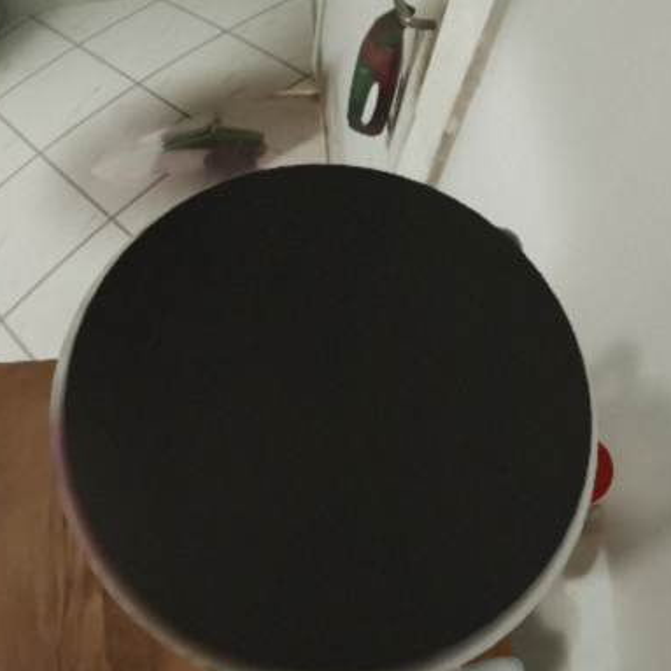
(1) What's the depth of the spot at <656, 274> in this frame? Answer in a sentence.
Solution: Along the camera's viewing axis, the spot at <656, 274> is 0.21 m out.
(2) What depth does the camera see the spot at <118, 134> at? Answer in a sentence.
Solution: The depth of the spot at <118, 134> is 1.45 m.
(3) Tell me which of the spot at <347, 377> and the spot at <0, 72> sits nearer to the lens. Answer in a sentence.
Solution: Between the spot at <347, 377> and the spot at <0, 72>, the one more in the foreground is the spot at <347, 377>.
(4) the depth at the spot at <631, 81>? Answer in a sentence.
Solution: The spot at <631, 81> sits 0.21 m from the camera.
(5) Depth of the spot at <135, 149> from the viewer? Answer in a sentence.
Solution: The spot at <135, 149> has a depth from the camera of 1.42 m.
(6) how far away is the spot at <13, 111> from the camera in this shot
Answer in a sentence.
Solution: The spot at <13, 111> sits 1.46 m from the camera.
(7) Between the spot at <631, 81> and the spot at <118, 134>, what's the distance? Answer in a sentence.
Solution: The spot at <118, 134> lies at a distance from the spot at <631, 81> of about 1.55 m.
